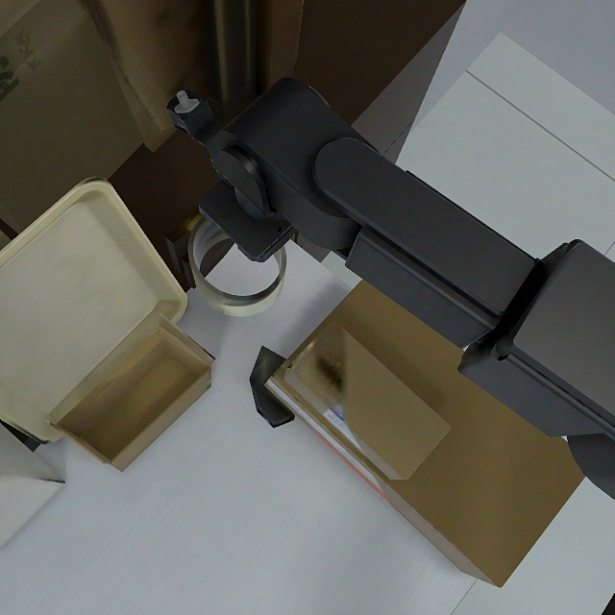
Input: Is the open brown cardboard box located at x=122, y=437 set back farther from the camera than the small brown parcel located at x=370, y=419?
Output: yes
Input: In this image, is the surface at x=142, y=364 over 40 centimeters away from the camera?
Output: yes
Input: How far is the surface at x=108, y=240 from me, looking through this camera in cm?
Output: 72.8 centimeters
